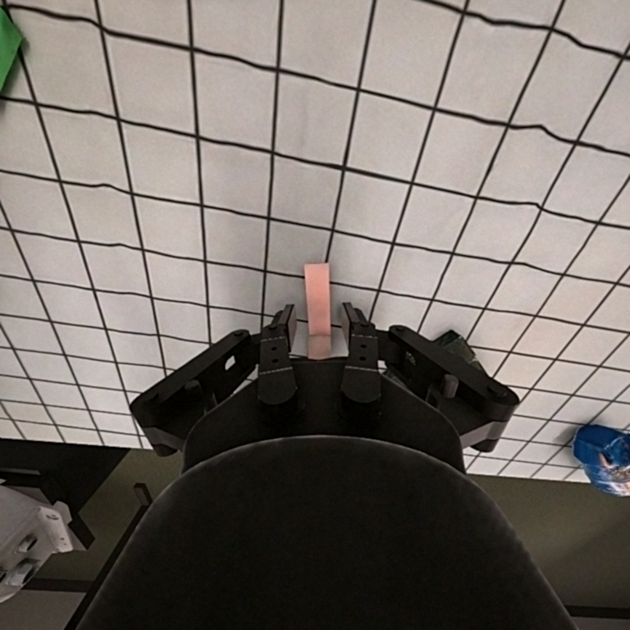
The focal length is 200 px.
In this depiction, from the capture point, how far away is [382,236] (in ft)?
0.475

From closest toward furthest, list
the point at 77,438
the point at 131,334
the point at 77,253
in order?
1. the point at 77,253
2. the point at 131,334
3. the point at 77,438

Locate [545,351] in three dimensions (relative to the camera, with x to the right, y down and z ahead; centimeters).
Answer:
(21.5, 3.4, 18.5)

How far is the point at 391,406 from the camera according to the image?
65mm

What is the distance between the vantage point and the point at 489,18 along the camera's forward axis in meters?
0.102

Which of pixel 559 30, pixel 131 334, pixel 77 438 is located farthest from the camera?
pixel 77 438

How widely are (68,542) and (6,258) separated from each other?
489mm

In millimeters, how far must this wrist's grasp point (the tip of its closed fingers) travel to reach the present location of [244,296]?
64

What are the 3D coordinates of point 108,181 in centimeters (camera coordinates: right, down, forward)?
(-13.8, -8.9, 13.2)

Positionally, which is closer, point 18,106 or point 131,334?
point 18,106

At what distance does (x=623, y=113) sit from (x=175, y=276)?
0.307 metres

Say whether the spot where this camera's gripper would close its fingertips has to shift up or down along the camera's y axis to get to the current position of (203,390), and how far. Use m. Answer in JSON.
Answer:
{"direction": "down", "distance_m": 0.030}

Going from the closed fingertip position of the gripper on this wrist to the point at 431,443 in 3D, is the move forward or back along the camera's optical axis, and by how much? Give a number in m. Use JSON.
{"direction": "back", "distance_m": 0.102}

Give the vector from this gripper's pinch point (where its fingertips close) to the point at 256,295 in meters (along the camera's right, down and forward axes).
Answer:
(-0.052, -0.018, 0.008)

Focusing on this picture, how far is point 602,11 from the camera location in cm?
10.0

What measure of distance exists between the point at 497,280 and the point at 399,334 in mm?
120

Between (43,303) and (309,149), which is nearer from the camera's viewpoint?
(309,149)

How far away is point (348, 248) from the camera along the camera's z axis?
0.149 meters

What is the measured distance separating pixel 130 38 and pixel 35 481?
0.501 meters

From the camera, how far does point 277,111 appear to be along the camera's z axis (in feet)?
0.384

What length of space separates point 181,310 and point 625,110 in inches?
12.69

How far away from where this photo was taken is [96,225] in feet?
0.470

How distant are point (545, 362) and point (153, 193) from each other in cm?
35.8

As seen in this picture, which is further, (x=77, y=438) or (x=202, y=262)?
(x=77, y=438)

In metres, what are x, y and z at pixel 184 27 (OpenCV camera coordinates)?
(-0.069, -0.151, 0.104)

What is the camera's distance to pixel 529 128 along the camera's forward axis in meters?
0.119

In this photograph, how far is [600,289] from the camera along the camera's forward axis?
160 millimetres
